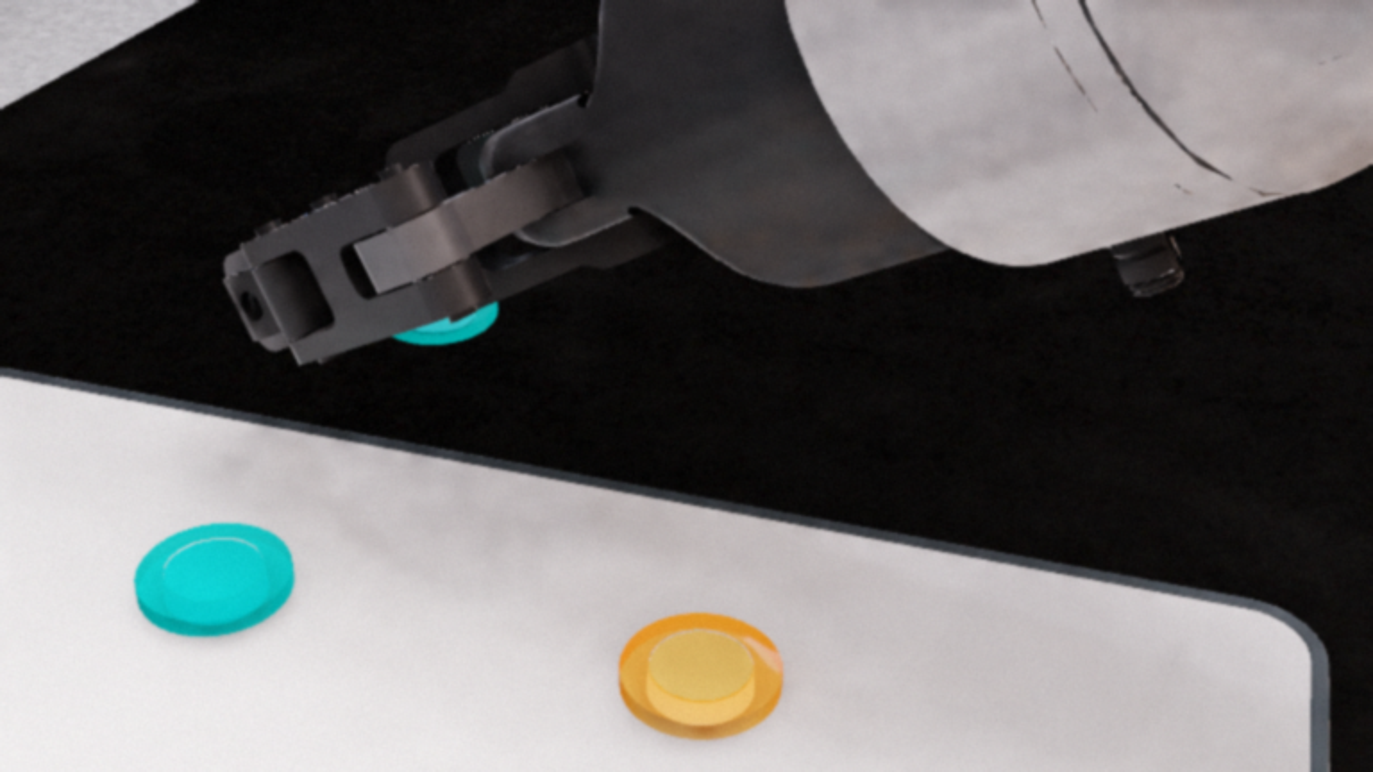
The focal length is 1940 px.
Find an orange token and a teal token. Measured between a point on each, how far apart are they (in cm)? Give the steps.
Orange token: pixel (742, 692), depth ≈ 32.9 cm
Teal token: pixel (204, 595), depth ≈ 34.8 cm
Offset across the image ≈ 9.7 cm
Depth offset = 34.8 - 32.9 = 1.9 cm
Distance = √(offset across the image² + depth offset²) = √(9.7² + 1.9²) = 9.9 cm
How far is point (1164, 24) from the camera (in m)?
0.239
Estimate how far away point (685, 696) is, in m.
0.329
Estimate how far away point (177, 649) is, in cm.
34.6
